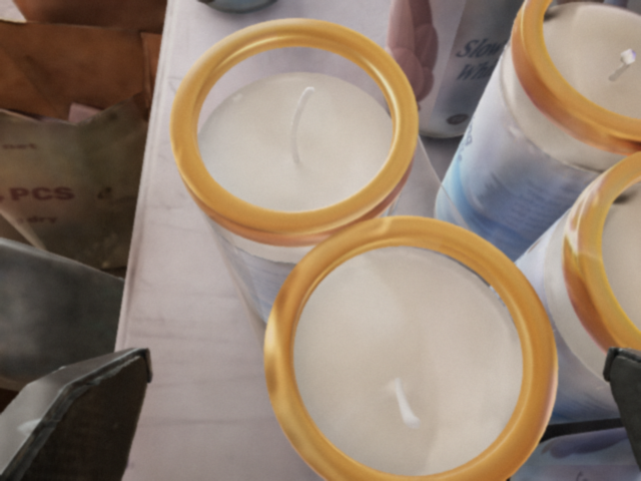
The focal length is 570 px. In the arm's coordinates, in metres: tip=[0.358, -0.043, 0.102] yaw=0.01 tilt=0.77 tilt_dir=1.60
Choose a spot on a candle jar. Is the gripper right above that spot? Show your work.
Candle jar: pixel (448, 374)
Going straight down, the gripper lands at: (362, 385)
Gap right in the picture ≈ 0.023 m
Gap up in the picture ≈ 0.004 m
Picture right, in the arm's axes = (cos(yaw), sin(yaw)) = (cos(0.01), sin(0.01)) = (1.000, 0.010)
Picture up, in the arm's axes = (-sin(yaw), cos(yaw)) = (-0.010, 1.000)
Move = gap right × picture right + gap up × picture up = 0.023 × (1.000, 0.010) + 0.004 × (-0.010, 1.000) = (0.023, 0.004) m
Target = tip + move = (0.358, -0.043) + (0.023, 0.004) = (0.381, -0.039) m
Length of the move = √(0.023² + 0.004²) = 0.023 m
Lined up (within 0.02 m)? 0.023 ≥ 0.02, so no
